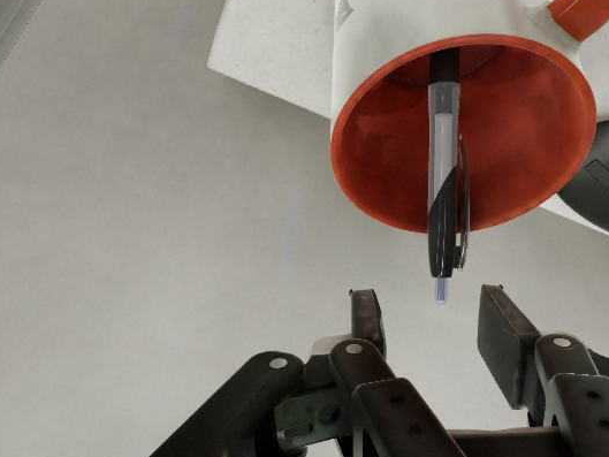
The remaining forward travel before the fingers are even with the spot at pixel [451, 400] is 10.2 cm.
Using the gripper's own axes, the move from the fingertips to the pen at [442, 248] is 0.8 cm to the right, 1.8 cm up and 1.8 cm forward.
Along the gripper's own axes, the spot at pixel [0, 44] is offset from the fingertips by 21.5 cm to the left, 9.7 cm up and 15.7 cm forward.
The sideways correction needed to align the end effector with the spot at pixel [451, 400] is 3.8 cm to the right.
